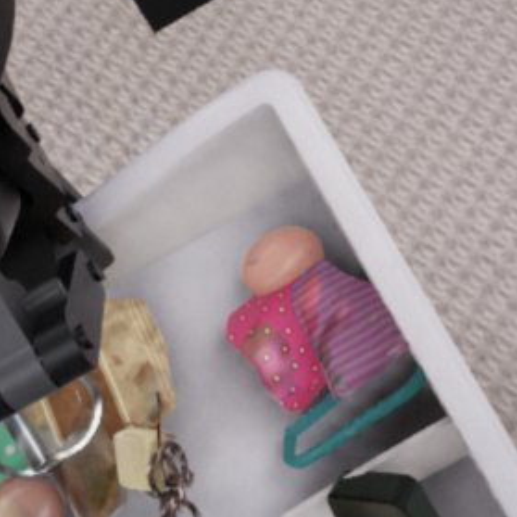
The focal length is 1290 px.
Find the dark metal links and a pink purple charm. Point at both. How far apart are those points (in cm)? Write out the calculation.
Dark metal links: pixel (176, 479), depth ≈ 28.9 cm
Pink purple charm: pixel (325, 304), depth ≈ 31.7 cm
Difference in the image plane ≈ 5.1 cm
Depth difference = 31.7 − 28.9 = 2.8 cm
Total distance = √(difference in the image plane² + depth difference²) = √(5.1² + 2.8²) = 5.8 cm
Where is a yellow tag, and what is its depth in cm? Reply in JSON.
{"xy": [126, 449], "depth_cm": 31.3}
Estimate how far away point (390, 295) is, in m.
0.277
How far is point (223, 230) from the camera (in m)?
0.352
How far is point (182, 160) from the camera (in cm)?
30.9
